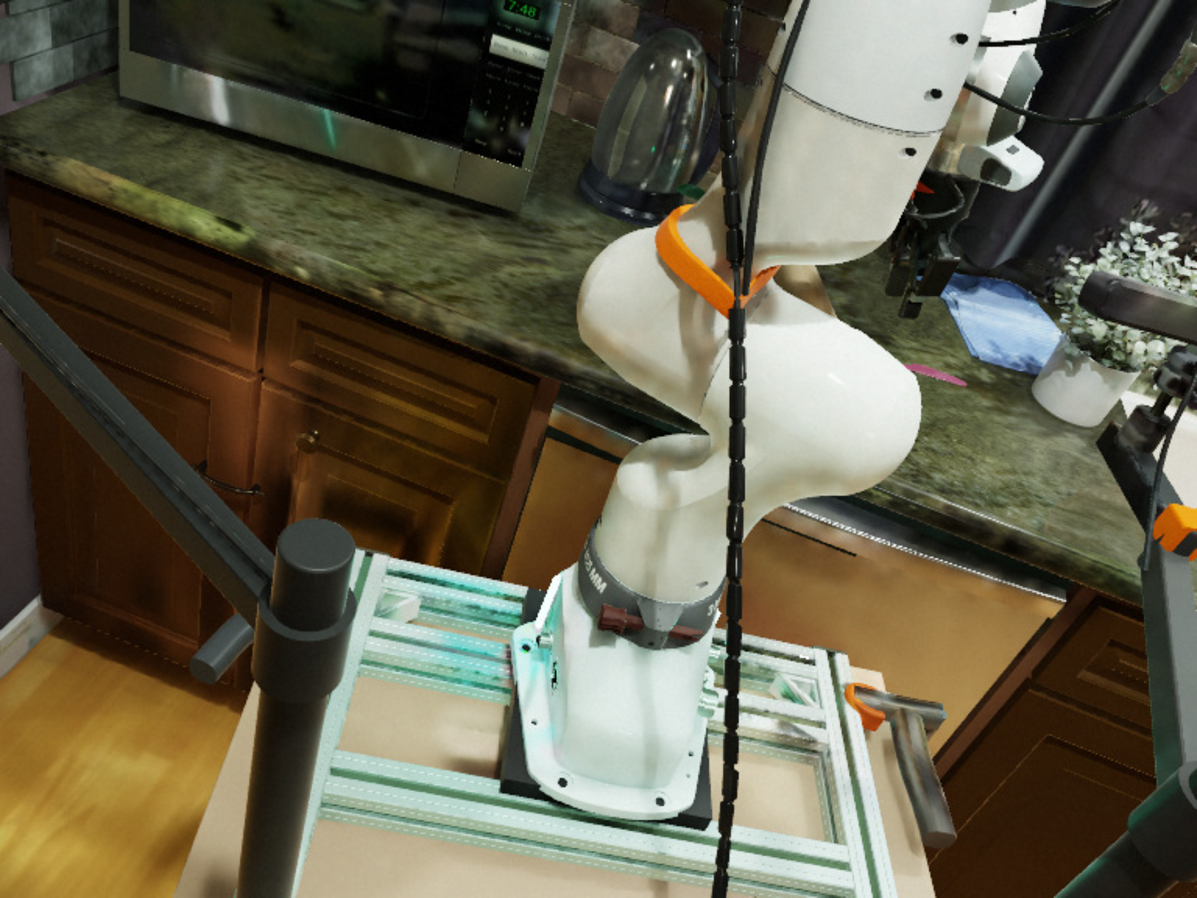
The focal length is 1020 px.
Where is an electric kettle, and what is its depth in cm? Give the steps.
Position in the image: (674, 139)
Edge pixels: (622, 205), (701, 47)
Size in pixels = √((701 - 622)² + (205 - 47)²) = 177 px
Actual size ≈ 21.9 cm
Distance = focal length · actual size / size in pixels = 1020 · 21.9 / 177 = 126.2 cm
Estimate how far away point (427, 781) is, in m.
0.784
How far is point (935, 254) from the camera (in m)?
1.080
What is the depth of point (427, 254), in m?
1.152
